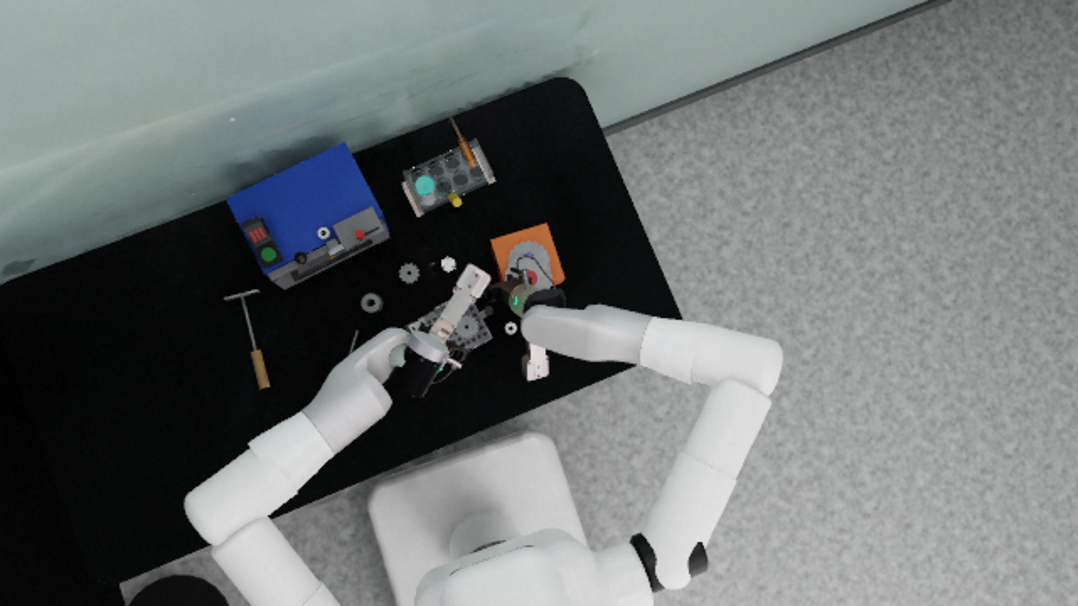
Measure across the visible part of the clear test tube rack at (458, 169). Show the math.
True size ≈ 18.0 cm
Edges: (406, 196), (486, 158)
Apparent size = √((486 − 406)² + (196 − 158)²) = 89 px
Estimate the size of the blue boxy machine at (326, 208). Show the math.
True size ≈ 22.9 cm
Edges: (249, 247), (368, 187)
Apparent size = √((368 − 249)² + (247 − 187)²) = 133 px
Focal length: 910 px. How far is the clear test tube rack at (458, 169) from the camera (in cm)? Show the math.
Depth = focal length × true size ÷ apparent size = 910 × 18.0 ÷ 89 = 184.0 cm
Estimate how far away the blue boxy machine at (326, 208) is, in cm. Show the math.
Depth = focal length × true size ÷ apparent size = 910 × 22.9 ÷ 133 = 156.7 cm
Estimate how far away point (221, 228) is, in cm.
174.6
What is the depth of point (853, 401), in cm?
258.6
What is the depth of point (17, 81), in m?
1.051
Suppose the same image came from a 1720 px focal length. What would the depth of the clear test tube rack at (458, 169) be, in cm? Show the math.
Depth = focal length × true size ÷ apparent size = 1720 × 18.0 ÷ 89 = 347.9 cm
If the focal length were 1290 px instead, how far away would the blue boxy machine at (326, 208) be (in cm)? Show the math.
Depth = focal length × true size ÷ apparent size = 1290 × 22.9 ÷ 133 = 222.1 cm
